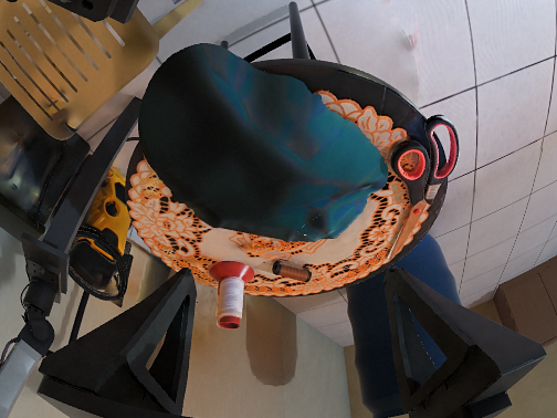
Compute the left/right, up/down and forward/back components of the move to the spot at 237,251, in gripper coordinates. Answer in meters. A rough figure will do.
Left: 0.06 m, down: 0.19 m, forward: 0.22 m
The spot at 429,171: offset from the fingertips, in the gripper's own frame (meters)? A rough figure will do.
Right: 0.17 m, down: 0.04 m, forward: 0.18 m
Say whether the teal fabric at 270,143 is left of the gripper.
Yep
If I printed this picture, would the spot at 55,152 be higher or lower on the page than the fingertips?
Higher
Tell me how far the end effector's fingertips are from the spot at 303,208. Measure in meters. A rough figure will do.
0.21 m
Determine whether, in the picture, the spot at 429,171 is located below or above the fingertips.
Above
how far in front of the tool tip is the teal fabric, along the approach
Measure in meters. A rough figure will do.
0.17 m
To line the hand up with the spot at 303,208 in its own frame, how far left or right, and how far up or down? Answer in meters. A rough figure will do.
Right: 0.02 m, down: 0.09 m
